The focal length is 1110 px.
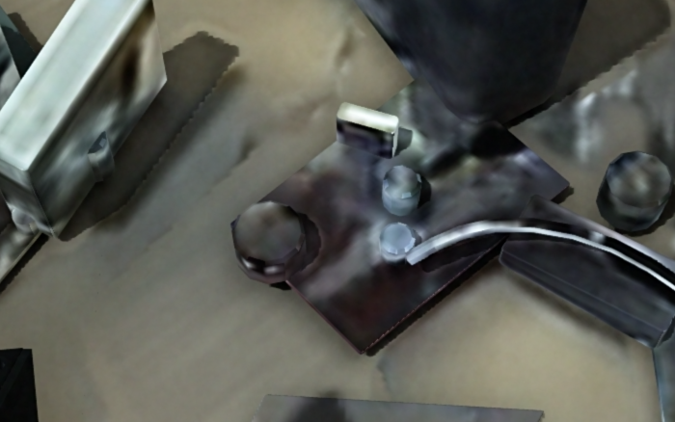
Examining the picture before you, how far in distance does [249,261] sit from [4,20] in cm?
9.3

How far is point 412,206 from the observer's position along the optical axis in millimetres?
245

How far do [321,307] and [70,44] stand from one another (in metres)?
0.076

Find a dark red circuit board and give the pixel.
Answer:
(337,234)

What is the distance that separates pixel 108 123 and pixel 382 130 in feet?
0.199

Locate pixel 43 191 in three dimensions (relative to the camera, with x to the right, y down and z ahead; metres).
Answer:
(-0.062, -0.004, 0.231)

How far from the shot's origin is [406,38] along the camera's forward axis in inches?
10.23

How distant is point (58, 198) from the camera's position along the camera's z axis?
0.239 m

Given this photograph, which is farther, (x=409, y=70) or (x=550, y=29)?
(x=409, y=70)

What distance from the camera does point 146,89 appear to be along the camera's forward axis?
0.255m

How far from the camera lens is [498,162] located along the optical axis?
254mm

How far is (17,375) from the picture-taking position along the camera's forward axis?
5.04 inches

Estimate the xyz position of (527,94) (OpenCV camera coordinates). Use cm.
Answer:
(4.4, -2.7, 25.7)

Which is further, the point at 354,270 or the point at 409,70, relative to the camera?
the point at 409,70

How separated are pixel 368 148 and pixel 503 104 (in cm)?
3.3

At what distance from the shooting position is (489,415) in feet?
0.765

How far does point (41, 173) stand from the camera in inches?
8.91

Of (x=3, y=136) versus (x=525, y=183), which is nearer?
(x=3, y=136)
